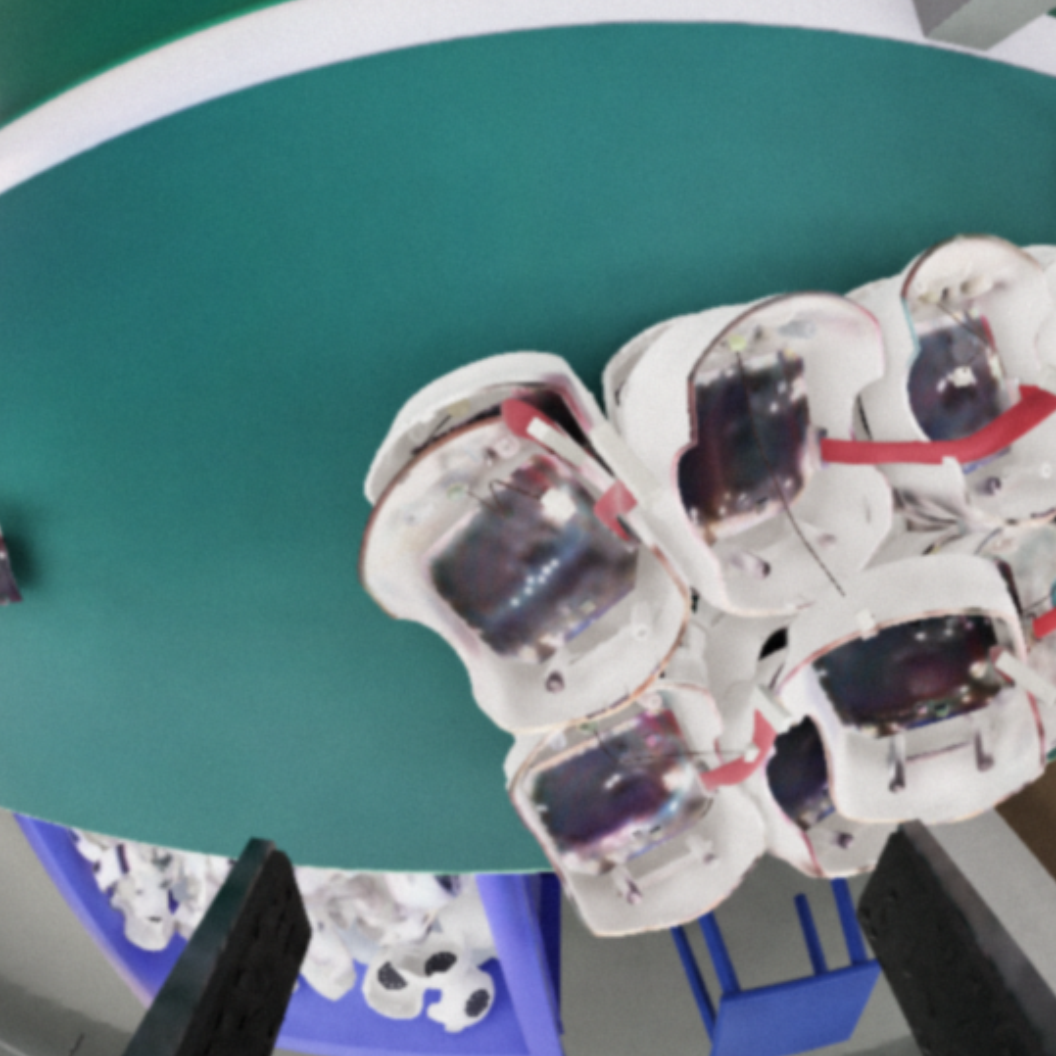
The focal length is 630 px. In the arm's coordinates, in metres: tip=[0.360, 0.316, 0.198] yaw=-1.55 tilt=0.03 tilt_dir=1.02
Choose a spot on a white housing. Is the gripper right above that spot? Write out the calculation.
White housing: at (880, 682)
Spot straight below the gripper: (576, 619)
Error right in the image ≈ 0.092 m
Error up in the image ≈ -0.009 m
Image right, in the arm's axes = (cos(yaw), sin(yaw)) = (cos(-1.55), sin(-1.55)) = (0.021, -1.000)
Image up, in the arm's axes = (-sin(yaw), cos(yaw)) = (1.000, 0.021)
Move = error right × image right + error up × image up = 0.092 × (0.021, -1.000) + (-0.009) × (1.000, 0.021) = (-0.007, -0.092) m
Goal = tip + move = (0.360, 0.316) + (-0.007, -0.092) = (0.353, 0.224) m
Distance to move = √((-0.007)² + (-0.092)²) = 0.092 m
Lined up (within 0.02 m)? 0.092 ≥ 0.02, so no
